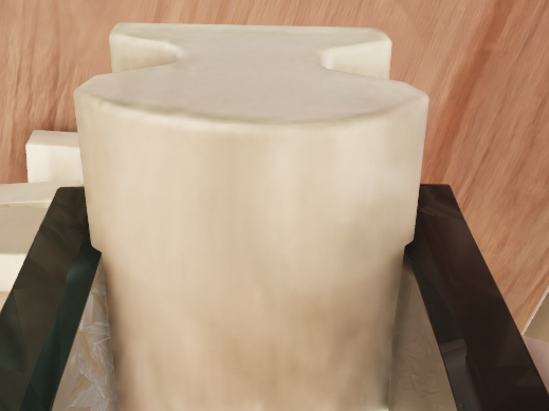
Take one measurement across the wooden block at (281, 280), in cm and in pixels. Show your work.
Physical size ~ 2.9 cm
Edges: (104, 277), (399, 283)
Apparent size = sqrt((399 - 104)**2 + (283 - 277)**2) = 295 px
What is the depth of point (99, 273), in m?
0.073
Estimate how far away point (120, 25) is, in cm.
8.7
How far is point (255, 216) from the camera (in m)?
0.065
